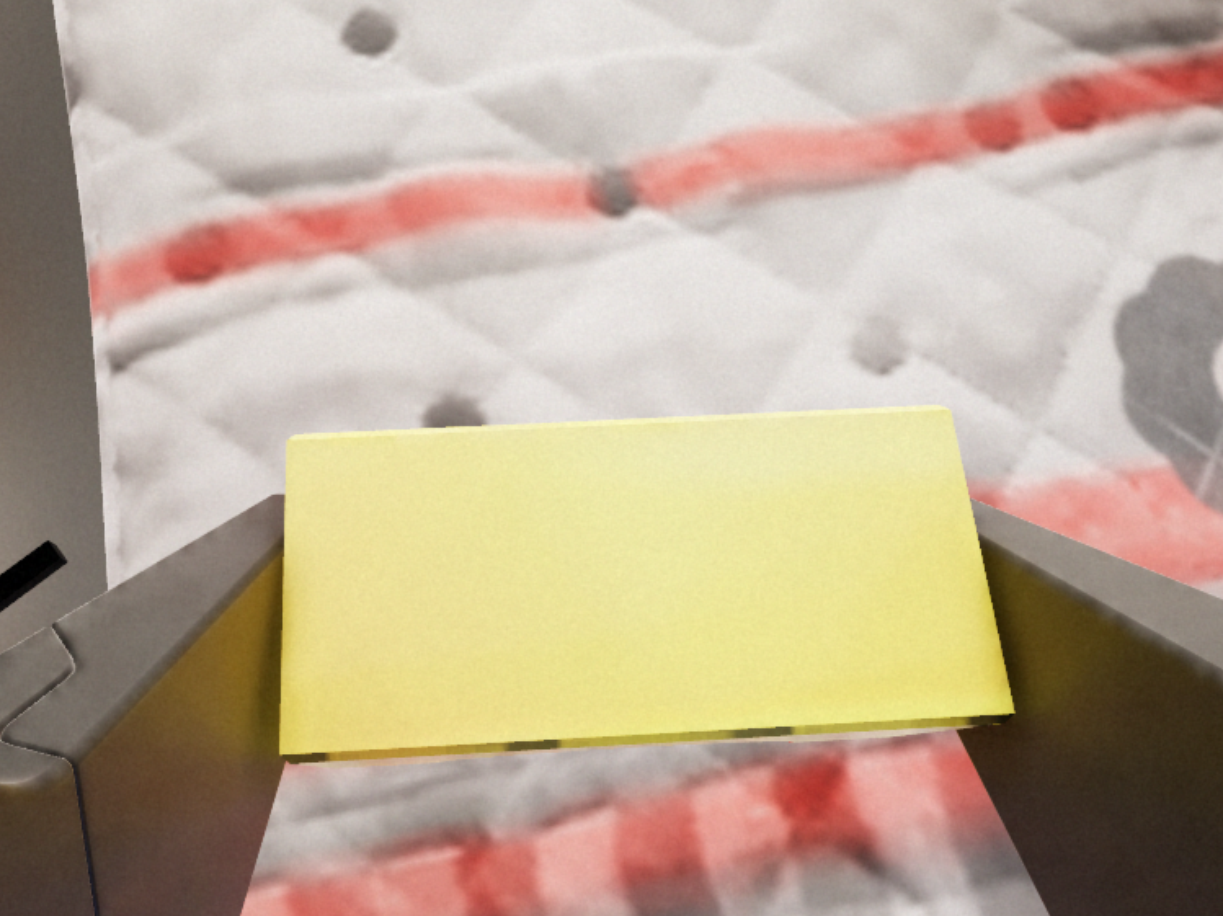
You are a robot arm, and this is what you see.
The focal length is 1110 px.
How wide do my fingers need to spread to hold the yellow block, in cm?
Answer: 2.7 cm
What's the range from the camera to the yellow block, in cm?
Answer: 9.2 cm
Give me the longest visible dimension of the yellow block. Give it in cm.
Answer: 5.9 cm
